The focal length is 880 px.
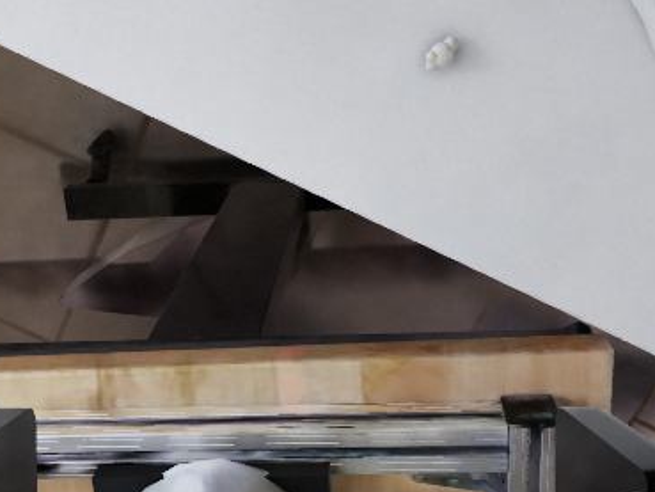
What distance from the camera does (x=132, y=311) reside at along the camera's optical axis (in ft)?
4.416

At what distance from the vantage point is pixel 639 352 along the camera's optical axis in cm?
144.7

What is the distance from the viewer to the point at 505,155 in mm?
587

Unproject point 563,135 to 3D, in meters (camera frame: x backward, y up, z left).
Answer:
(-0.580, 0.072, -0.155)

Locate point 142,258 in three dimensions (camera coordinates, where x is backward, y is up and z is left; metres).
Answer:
(-1.315, -0.019, 0.277)

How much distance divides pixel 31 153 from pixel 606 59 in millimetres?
1050

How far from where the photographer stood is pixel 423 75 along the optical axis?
22.51 inches

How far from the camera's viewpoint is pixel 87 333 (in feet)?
4.892

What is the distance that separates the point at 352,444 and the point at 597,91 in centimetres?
29.2

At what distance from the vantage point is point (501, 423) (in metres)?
0.616

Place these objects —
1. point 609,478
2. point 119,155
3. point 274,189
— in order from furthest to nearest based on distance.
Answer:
point 119,155 → point 274,189 → point 609,478

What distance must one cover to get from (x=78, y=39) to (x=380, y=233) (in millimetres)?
870

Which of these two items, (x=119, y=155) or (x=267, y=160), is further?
(x=119, y=155)

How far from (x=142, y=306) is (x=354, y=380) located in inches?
29.82

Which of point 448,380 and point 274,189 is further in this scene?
point 274,189

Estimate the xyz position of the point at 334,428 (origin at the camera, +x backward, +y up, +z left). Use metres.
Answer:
(-0.621, -0.129, -0.005)

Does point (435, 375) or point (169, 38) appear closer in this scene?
point (169, 38)

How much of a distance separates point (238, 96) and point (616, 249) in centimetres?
27.7

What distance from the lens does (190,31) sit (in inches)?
22.44

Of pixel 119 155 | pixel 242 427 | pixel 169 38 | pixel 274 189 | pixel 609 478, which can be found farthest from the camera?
pixel 119 155

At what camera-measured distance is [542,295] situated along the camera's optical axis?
24.38 inches

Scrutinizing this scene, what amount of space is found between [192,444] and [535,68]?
0.350 m

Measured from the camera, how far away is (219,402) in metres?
0.659
